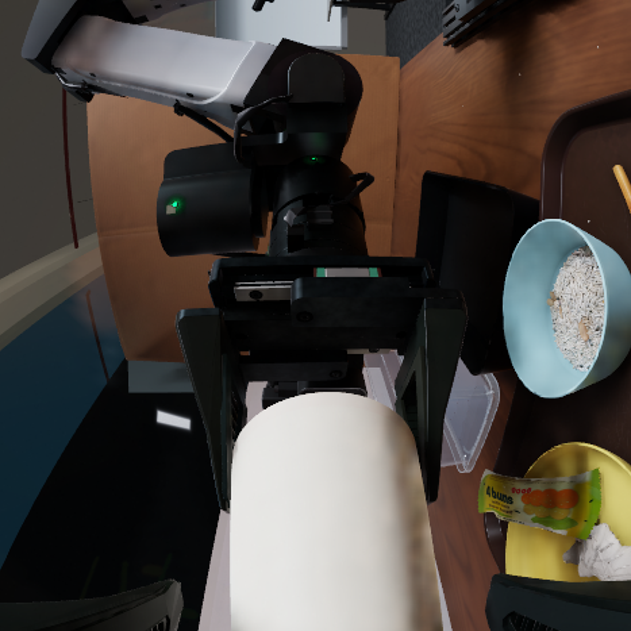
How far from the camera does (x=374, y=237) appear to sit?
88.9 cm

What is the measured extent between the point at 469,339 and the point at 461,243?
0.467 feet

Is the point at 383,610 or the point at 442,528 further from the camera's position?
the point at 442,528

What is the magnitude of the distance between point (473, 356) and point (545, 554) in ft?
0.711

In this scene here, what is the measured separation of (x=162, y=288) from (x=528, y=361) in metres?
0.902

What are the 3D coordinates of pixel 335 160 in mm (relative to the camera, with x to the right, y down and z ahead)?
(14, -102, 231)

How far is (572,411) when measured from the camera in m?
0.236

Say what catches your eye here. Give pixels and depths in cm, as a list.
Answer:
- crumpled white tissue (597, 553): 15.3 cm
- white cup (320, 600): 6.4 cm
- light blue bowl (519, 333): 26.8 cm
- clear plastic bin (492, 387): 36.2 cm

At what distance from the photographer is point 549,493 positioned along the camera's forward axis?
0.717ft

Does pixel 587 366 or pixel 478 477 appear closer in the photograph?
pixel 587 366

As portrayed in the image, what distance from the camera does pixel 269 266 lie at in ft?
0.529

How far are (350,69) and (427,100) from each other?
0.471 m

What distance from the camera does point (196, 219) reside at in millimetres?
211

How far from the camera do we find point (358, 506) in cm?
8.7

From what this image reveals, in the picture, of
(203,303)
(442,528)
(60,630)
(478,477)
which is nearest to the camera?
(60,630)

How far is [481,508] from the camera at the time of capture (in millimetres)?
288

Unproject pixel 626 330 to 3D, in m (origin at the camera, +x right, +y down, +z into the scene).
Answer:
(0.182, 0.004, 0.165)

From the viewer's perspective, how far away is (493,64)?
0.330 metres
